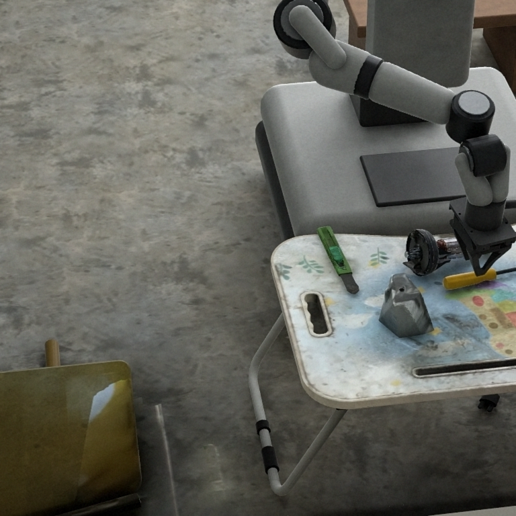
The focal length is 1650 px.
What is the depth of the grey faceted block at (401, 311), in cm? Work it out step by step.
Actual size: about 9.1 cm
Opposite edges: (390, 278), (410, 336)
Apparent size = sqrt((410 - 390)^2 + (336 - 278)^2) = 61 px
Depth = focal length * actual size / apparent size = 1650 * 9.1 / 61 = 246.1 cm
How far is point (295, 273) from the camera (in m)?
2.58
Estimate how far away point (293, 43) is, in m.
2.43
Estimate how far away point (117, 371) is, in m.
2.67
